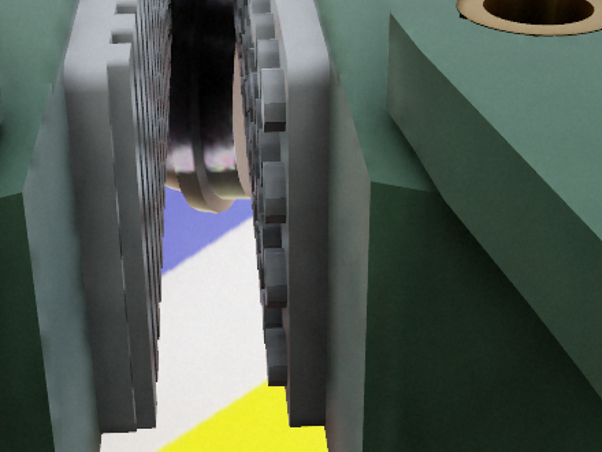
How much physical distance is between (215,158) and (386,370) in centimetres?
8.3

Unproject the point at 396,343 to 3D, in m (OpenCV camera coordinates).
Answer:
(0.004, 0.004, 0.045)

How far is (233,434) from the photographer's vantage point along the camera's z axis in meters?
0.226

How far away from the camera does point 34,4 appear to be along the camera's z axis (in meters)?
0.059

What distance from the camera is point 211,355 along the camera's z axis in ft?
0.737

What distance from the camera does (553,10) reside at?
0.151 ft

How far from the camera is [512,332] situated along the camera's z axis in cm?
4.4

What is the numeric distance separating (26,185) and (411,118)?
14 mm

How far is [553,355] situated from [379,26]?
0.019 m

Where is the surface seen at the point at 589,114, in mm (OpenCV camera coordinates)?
(9, -3, 36)

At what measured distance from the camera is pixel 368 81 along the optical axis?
50 mm

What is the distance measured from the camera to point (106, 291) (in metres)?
0.060

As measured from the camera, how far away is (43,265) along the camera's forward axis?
0.046 metres

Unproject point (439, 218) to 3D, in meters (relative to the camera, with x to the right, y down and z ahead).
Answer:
(0.005, 0.000, 0.042)

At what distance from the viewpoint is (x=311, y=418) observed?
64 millimetres

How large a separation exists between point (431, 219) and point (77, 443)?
22 millimetres
